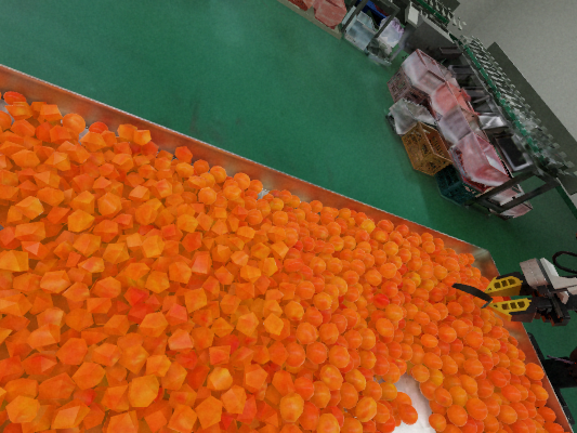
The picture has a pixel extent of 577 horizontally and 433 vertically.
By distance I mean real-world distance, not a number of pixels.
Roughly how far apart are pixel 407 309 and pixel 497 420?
0.230 meters

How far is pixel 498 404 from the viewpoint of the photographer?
22.98 inches

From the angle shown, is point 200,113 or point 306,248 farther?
point 200,113

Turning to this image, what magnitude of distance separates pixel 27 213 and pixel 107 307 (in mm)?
148

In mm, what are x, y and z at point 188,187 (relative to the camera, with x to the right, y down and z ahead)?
(-165, -47, 482)

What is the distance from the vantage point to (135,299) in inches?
13.08

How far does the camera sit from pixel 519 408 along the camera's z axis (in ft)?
1.895

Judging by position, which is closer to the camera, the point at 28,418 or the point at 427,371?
the point at 28,418

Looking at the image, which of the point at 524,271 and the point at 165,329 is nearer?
the point at 165,329

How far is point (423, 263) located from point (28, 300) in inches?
26.43

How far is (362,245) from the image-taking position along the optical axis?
0.595 meters

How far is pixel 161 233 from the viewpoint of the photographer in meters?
0.389

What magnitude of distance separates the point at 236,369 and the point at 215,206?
0.758 feet

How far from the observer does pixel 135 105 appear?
159.9 cm

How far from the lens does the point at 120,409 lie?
27.8cm

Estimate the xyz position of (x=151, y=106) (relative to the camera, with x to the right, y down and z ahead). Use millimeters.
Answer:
(-786, -626, 1653)

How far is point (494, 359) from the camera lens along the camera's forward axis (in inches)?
24.77
